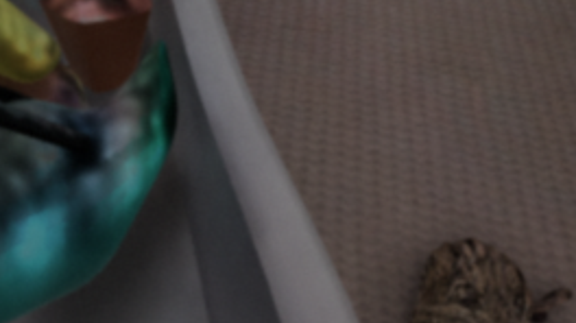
Q: Find the depth of point column 393, row 156. Measure in centimeters.
A: 37.2 cm
Q: depth from camera for the teal pouch at column 20, row 188
Measure in centimeters.
A: 6.5 cm
Q: Estimate the true distance between the teal pouch at column 20, row 188 and point column 535, row 232. Measure in centimeters.
A: 35.0 cm
Q: Point column 441, row 295 is how far from the camera? Measure in centimeters.
A: 29.4 cm
Q: What distance separates point column 535, row 232 from the camera? Measure in centimeters.
A: 36.3 cm
Q: Tell me how far into the scene point column 60, row 206 sits, measured from the camera. Measure in centimeters.
A: 6.9 cm
Q: Estimate the real-world distance between point column 441, row 295 and point column 60, row 206. Measure in centimeters.
A: 25.5 cm
Q: Need depth of point column 241, row 7 from the camera. Measure in centimeters.
A: 42.0 cm
